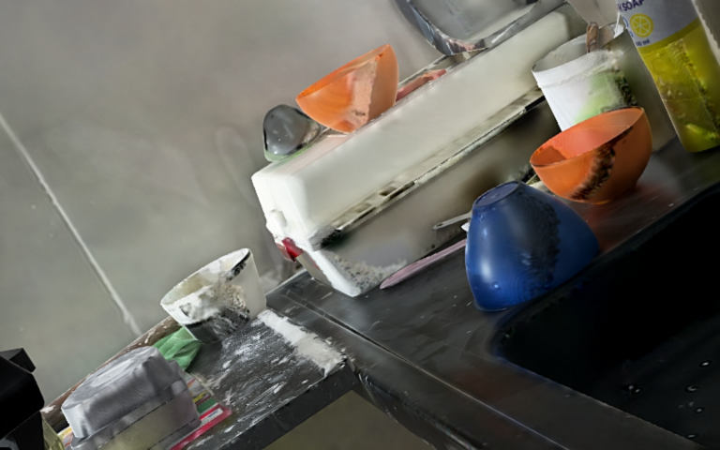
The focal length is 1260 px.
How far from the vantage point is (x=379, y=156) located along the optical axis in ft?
4.395

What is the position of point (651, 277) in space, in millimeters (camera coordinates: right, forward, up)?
(255, 1103, -46)

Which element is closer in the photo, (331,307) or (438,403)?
(438,403)

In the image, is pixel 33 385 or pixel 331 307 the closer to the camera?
pixel 33 385

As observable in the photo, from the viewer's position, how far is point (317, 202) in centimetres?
132.2

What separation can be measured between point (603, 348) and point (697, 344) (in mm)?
81

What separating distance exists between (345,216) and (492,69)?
23.2cm

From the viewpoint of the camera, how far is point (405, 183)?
133.6 cm

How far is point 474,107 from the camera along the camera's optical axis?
136.3 cm

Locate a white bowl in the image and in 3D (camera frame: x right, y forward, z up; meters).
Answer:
(212, 319), at (-0.163, 1.389, -0.104)

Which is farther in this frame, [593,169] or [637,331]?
[593,169]

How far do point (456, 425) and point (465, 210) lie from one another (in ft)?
1.724

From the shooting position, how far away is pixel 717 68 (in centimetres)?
120.4

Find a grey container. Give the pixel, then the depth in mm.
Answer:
(119, 401), 1123 mm

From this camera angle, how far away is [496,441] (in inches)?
32.15

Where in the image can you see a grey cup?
[277,127]

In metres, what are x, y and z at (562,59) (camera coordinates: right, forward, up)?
(0.220, 1.374, 0.181)

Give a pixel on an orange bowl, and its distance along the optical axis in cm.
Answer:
(613, 165), 118.2 cm

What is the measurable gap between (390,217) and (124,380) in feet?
1.177

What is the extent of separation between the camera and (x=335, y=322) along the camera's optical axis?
1.307 meters

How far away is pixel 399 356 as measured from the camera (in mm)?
1112
